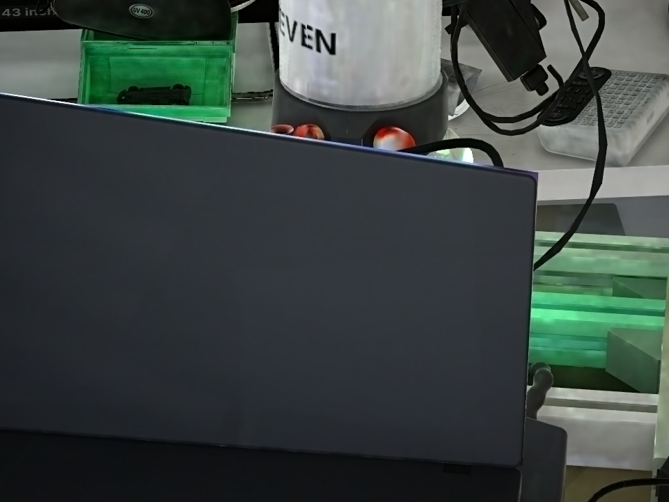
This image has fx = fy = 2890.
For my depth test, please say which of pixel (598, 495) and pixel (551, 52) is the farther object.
pixel (551, 52)
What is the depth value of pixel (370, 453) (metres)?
1.7 metres
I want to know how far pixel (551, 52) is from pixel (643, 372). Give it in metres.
0.8 metres
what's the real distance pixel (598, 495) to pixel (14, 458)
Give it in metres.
0.4 metres
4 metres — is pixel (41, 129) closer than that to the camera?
yes
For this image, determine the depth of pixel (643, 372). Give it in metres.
2.0 metres
